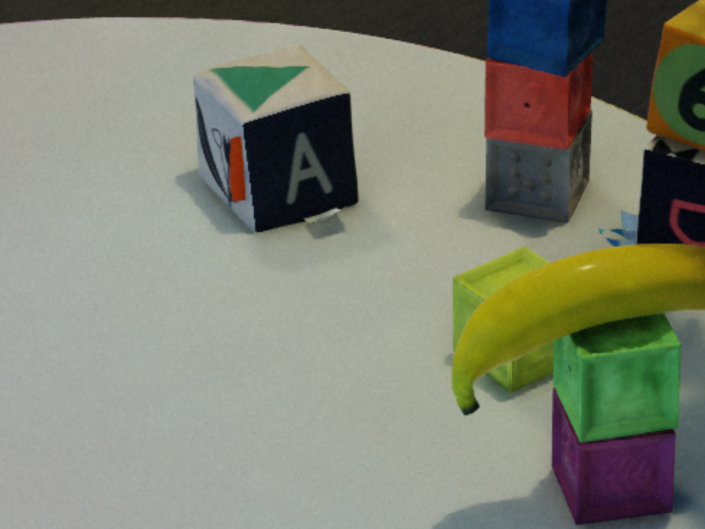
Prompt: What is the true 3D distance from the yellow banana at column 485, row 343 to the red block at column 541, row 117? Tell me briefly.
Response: The distance is about 0.31 m.

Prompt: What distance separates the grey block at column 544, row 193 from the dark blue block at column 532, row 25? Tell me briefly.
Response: approx 0.12 m

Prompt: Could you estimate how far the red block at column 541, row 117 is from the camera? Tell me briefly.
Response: About 1.63 m from the camera.

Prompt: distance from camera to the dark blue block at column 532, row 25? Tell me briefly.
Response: That's 1.60 m.

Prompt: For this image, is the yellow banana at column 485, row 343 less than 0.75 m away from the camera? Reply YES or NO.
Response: NO

